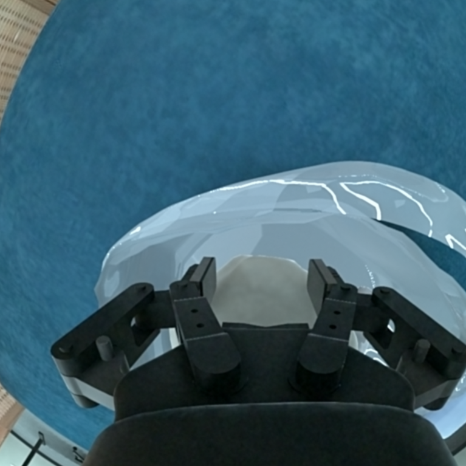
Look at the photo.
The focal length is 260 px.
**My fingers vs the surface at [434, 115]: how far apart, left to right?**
0.181m to the right.

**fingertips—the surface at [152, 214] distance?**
About 0.138m.

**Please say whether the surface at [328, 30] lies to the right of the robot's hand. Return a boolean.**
True

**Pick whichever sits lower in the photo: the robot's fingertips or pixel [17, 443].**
Pixel [17, 443].

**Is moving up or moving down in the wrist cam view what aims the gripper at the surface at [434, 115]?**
Up.

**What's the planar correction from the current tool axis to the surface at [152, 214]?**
0.105m to the left, 0.019m up.

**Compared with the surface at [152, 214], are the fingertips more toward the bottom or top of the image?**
Bottom.

